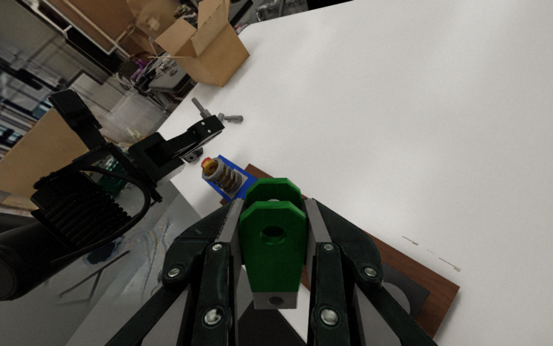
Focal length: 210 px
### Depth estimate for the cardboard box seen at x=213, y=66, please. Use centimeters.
That's 56.9 cm.

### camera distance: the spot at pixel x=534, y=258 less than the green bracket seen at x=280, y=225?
nope

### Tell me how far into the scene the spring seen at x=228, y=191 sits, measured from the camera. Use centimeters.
26.0 cm.

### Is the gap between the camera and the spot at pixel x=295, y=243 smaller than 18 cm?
yep

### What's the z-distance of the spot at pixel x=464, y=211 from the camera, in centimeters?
The camera is 19.6 cm from the spot at pixel x=464, y=211.

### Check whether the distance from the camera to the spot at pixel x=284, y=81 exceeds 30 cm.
yep

